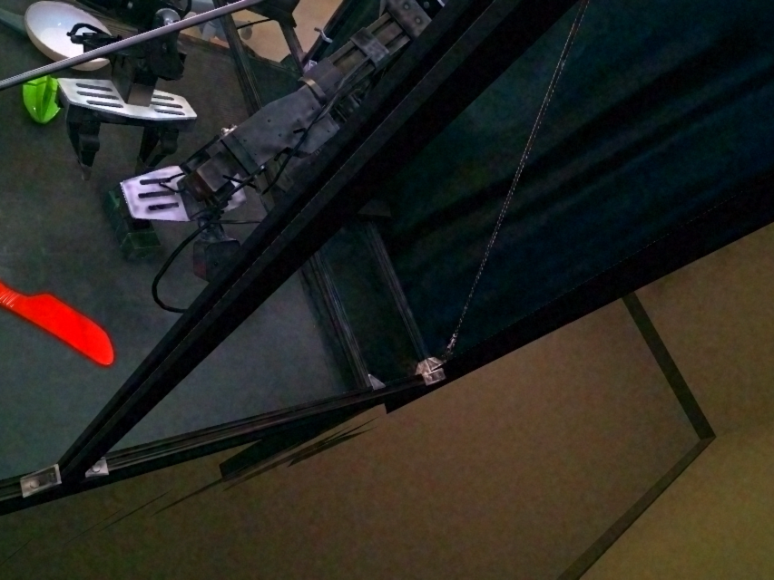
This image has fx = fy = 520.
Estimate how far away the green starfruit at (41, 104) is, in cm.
65.7
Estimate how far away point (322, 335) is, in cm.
85.4
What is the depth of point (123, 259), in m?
0.697
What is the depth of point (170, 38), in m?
0.549
